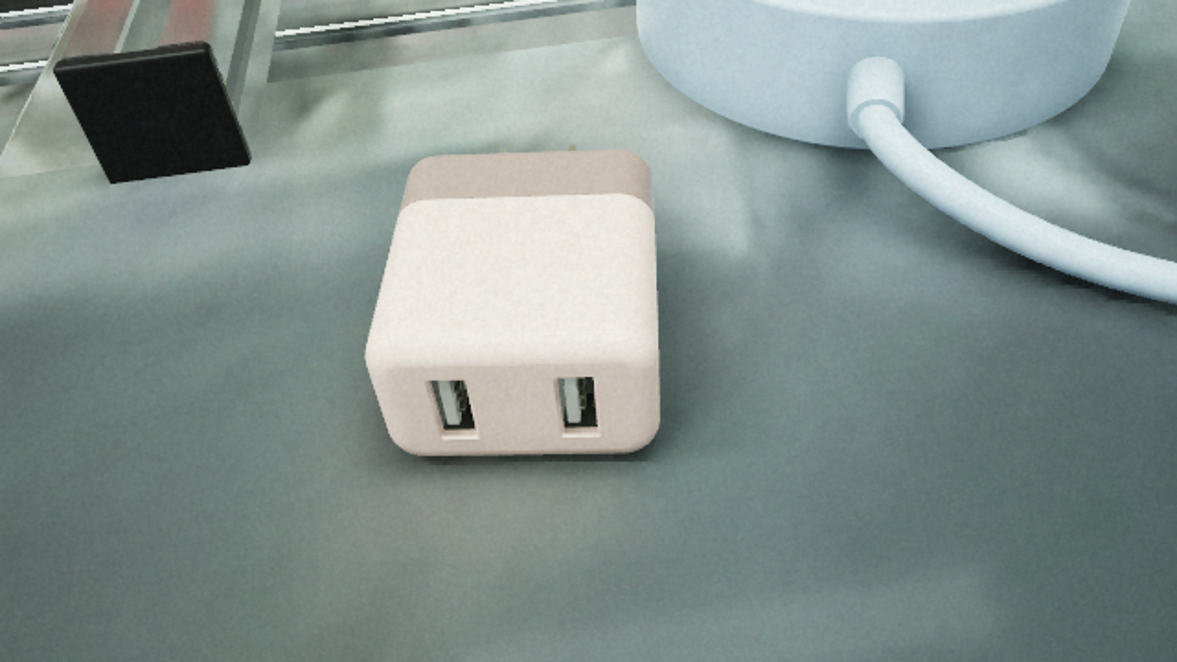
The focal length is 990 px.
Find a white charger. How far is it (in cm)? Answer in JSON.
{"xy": [525, 366], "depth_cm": 13.6}
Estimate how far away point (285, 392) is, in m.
0.17
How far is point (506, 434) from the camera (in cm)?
14.7
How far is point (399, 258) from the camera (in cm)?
14.7
